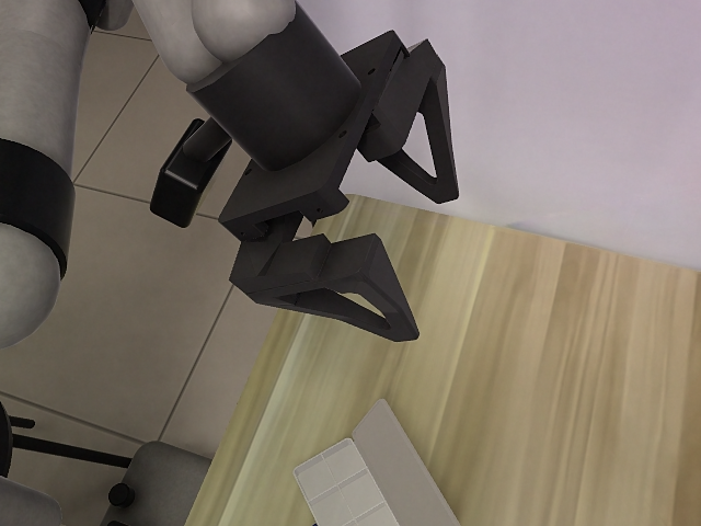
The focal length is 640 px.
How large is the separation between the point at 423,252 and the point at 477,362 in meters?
0.144

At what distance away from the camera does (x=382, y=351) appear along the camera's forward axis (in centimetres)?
67.9

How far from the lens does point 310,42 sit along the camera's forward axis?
0.801 ft

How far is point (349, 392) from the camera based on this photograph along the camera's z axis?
25.98 inches

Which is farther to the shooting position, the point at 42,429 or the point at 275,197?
the point at 42,429

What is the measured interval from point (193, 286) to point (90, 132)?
0.682 m

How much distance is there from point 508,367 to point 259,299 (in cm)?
44.0

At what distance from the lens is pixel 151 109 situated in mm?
1959

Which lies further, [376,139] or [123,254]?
[123,254]

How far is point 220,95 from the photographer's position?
241 millimetres

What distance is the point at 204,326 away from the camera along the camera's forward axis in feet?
5.110

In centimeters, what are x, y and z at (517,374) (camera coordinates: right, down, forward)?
(17.0, 11.3, 65.0)

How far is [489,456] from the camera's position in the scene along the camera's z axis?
612mm

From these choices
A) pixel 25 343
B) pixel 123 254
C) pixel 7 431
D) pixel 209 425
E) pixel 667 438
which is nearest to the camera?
pixel 667 438

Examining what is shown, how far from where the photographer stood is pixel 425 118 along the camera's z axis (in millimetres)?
318

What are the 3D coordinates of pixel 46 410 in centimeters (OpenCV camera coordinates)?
(-71.1, 34.5, 149.1)

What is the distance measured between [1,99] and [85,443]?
1.224 m

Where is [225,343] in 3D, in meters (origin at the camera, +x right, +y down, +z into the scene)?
(-0.301, 0.193, 1.527)

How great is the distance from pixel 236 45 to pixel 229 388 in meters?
1.312

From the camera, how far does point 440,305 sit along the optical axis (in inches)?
27.51

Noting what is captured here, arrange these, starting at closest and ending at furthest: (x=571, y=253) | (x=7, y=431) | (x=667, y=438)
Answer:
(x=667, y=438) → (x=571, y=253) → (x=7, y=431)

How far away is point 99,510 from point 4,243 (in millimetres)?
1210

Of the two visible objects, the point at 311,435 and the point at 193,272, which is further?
the point at 193,272
